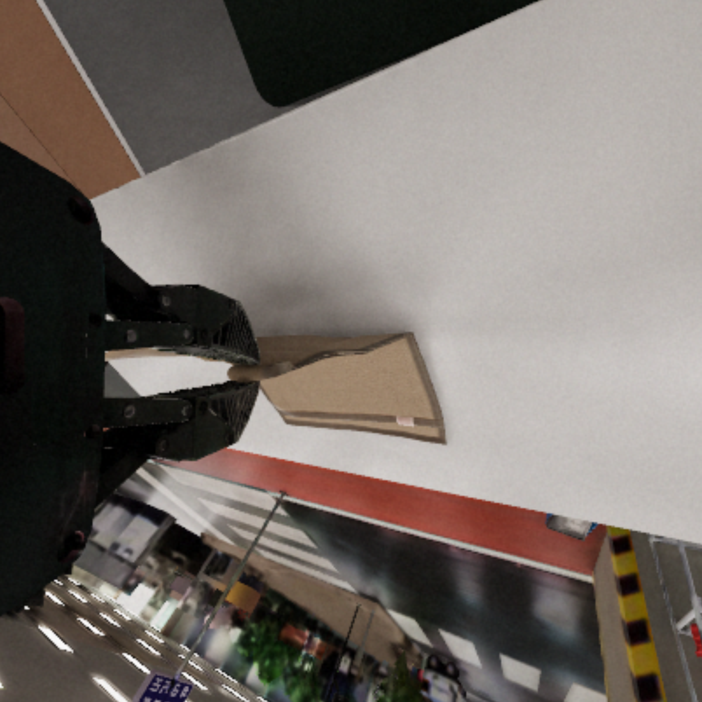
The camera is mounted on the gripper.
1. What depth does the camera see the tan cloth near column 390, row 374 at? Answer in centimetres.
About 42.2cm.
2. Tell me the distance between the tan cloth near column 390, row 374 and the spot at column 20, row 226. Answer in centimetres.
About 38.4cm.
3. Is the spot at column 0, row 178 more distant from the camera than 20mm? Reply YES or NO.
YES.
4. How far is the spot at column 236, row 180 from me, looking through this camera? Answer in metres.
About 0.352m.
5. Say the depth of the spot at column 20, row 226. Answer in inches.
About 2.4in.
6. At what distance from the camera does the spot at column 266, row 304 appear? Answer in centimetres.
About 45.3cm.
